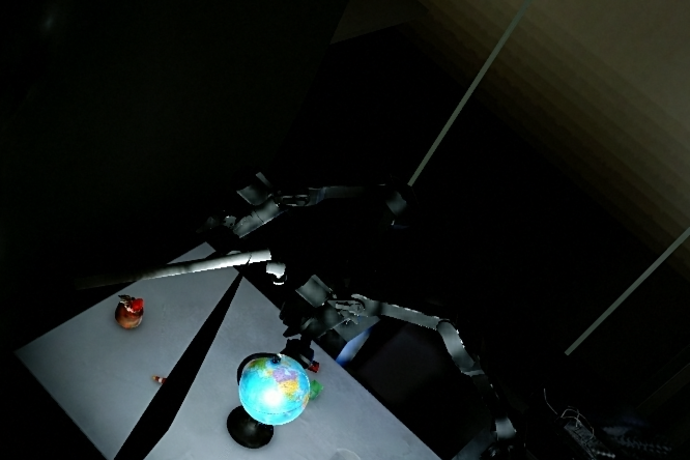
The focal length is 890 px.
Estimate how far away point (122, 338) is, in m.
1.88
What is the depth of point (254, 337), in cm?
201.9
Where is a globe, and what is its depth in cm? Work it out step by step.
Location: (282, 379)
Opposite edges: (239, 395), (303, 409)
Apparent size = √((303 − 239)² + (409 − 395)²) = 66 px
Real size ≈ 12.6 cm
Distance from the camera = focal length × real size ÷ apparent size = 890 × 12.6 ÷ 66 = 169.9 cm
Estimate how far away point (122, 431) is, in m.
1.74
